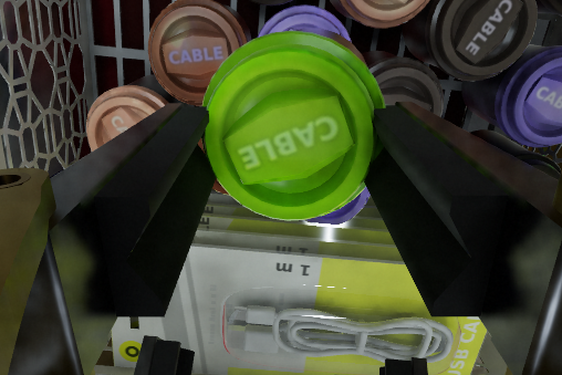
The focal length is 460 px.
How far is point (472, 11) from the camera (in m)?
0.218
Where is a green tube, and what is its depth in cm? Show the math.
Position in the image: (292, 94)
Endpoints: (293, 30), (293, 220)
Size in the image = 220 - 30 = 190 px
Real size: about 4.8 cm
Depth = focal length * real size / size in the image = 460 * 4.8 / 190 = 11.6 cm
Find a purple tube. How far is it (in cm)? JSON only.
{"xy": [538, 113], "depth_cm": 23.7}
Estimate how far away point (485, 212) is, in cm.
6.4
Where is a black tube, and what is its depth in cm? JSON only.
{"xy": [469, 44], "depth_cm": 22.2}
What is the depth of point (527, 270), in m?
0.058
